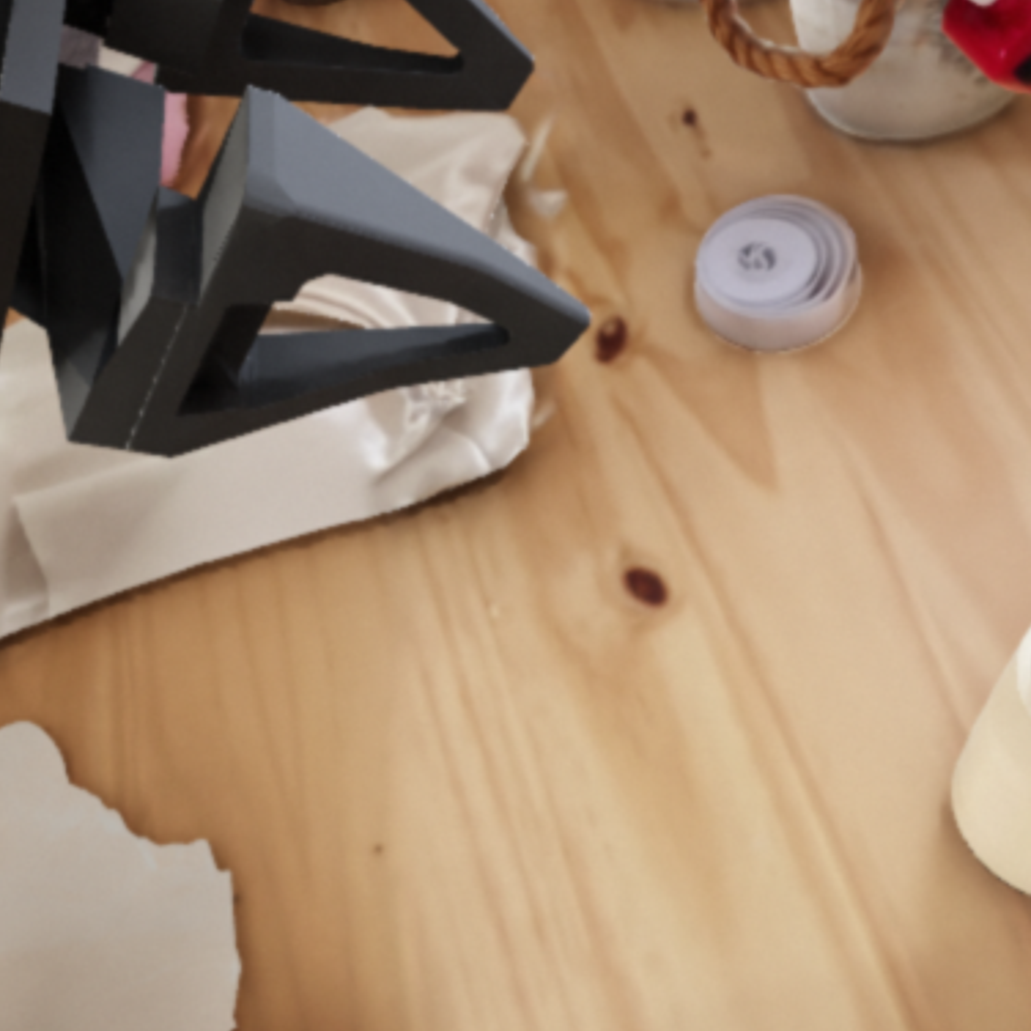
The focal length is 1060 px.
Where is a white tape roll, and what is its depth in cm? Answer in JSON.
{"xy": [796, 245], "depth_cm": 39.8}
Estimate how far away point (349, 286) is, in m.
0.43
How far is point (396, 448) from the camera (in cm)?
40.7
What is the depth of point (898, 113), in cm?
41.4
